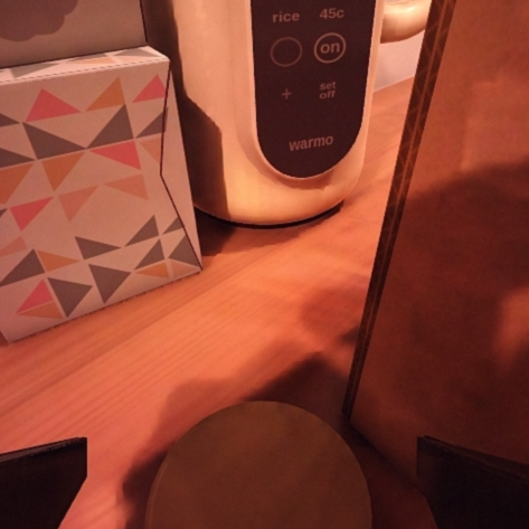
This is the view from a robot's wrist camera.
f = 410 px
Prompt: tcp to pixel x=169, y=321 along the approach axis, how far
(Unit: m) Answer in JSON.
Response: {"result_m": 0.116}

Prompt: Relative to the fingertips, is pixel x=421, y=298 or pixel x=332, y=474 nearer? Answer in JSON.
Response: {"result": "pixel x=332, y=474"}

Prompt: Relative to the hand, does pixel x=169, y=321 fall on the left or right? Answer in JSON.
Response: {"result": "left"}

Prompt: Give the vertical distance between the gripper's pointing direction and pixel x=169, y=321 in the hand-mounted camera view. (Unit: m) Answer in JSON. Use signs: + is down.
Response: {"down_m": -0.027}

